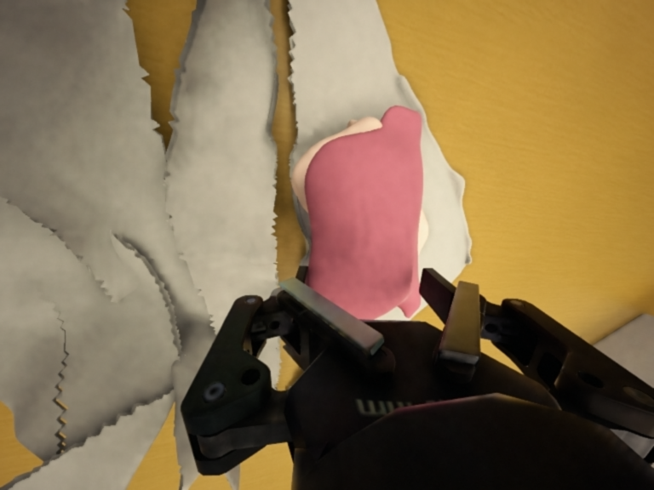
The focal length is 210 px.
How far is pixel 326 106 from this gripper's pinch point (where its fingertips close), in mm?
144

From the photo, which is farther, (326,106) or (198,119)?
(326,106)

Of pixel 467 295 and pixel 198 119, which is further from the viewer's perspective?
pixel 198 119

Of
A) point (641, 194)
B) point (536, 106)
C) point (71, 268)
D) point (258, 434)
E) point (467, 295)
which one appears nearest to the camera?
point (258, 434)

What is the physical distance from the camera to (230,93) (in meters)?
0.149

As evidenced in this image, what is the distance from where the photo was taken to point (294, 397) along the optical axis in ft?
0.207

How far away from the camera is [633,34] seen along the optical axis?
0.261 meters

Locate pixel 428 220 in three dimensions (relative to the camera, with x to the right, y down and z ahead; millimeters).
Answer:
(121, -29, 250)

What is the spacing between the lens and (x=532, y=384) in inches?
2.66

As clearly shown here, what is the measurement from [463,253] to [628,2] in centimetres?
34.1

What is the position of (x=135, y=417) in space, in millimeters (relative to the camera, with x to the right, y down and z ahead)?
(-129, 116, 142)

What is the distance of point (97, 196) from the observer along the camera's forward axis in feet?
0.472

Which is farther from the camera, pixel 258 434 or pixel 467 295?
pixel 467 295

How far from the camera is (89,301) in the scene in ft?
0.551

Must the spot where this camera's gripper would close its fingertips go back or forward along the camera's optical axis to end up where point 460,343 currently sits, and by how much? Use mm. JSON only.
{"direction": "back", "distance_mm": 100}

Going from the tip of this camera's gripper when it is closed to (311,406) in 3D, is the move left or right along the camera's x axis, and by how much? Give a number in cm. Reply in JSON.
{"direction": "left", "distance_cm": 3.3}

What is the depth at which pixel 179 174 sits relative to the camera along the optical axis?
147mm

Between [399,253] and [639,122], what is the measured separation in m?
0.471

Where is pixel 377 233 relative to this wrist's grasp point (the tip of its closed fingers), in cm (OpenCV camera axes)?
(0.4, -2.9, -3.4)

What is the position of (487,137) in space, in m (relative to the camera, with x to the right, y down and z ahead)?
(0.187, -0.125, 0.245)

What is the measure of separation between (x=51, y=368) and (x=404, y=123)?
317mm

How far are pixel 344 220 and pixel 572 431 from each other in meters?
0.110

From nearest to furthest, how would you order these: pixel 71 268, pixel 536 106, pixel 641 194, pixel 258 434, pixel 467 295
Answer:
1. pixel 258 434
2. pixel 467 295
3. pixel 71 268
4. pixel 536 106
5. pixel 641 194

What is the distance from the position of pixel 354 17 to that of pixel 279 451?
0.501 m

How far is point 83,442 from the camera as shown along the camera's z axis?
13.1 centimetres

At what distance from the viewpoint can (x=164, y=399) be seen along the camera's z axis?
0.152m

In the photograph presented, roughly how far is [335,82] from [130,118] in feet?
0.503
